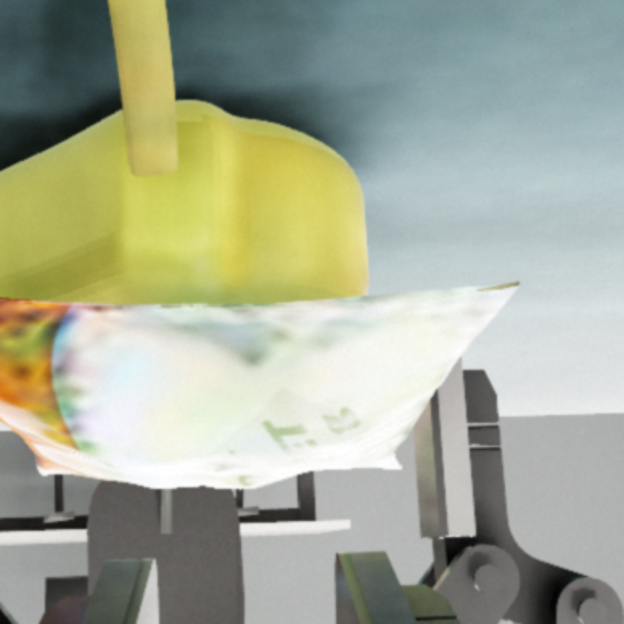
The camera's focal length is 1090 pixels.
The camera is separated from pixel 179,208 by 17 cm.
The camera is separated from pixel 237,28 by 16 cm.
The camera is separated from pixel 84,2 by 15 cm.
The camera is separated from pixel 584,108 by 19 cm.
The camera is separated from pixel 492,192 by 24 cm.
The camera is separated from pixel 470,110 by 19 cm.
